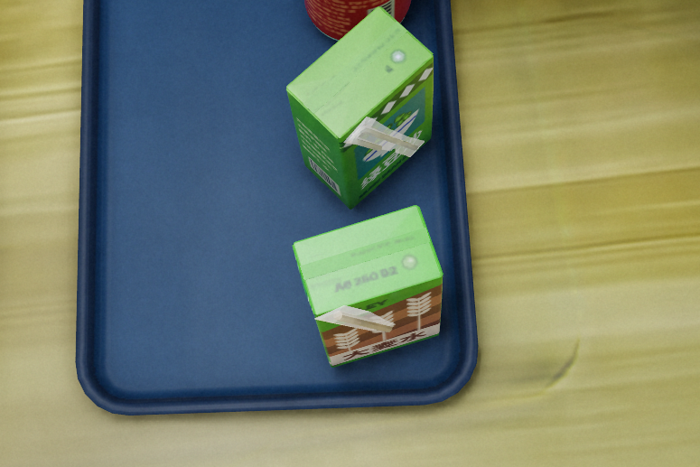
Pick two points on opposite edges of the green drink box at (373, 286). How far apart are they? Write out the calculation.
Actual size ~ 6.2 cm
Endpoints: (310, 306), (440, 266)
Apparent size = sqrt((440 - 310)**2 + (306 - 266)**2) = 136 px
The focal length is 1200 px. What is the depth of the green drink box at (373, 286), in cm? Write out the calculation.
Depth = focal length * actual size / apparent size = 1200 * 6.2 / 136 = 54.7 cm
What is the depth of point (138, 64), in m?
0.713
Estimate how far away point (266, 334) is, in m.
0.655
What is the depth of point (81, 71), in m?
0.706
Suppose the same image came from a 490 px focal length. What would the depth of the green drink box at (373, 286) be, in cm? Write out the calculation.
Depth = focal length * actual size / apparent size = 490 * 6.2 / 136 = 22.3 cm
